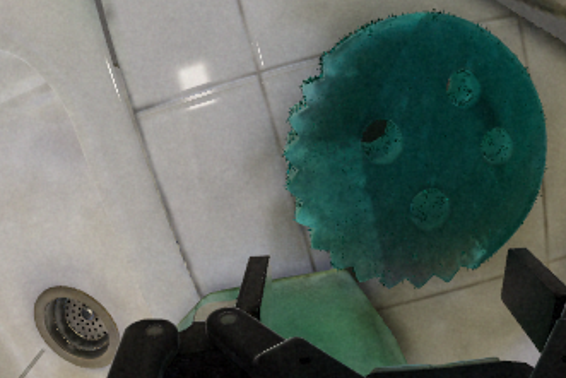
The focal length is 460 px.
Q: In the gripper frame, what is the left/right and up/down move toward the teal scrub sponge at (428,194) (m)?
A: Shift 0.018 metres right and 0.022 metres up.
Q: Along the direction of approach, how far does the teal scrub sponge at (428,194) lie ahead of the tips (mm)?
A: 17 millimetres more.
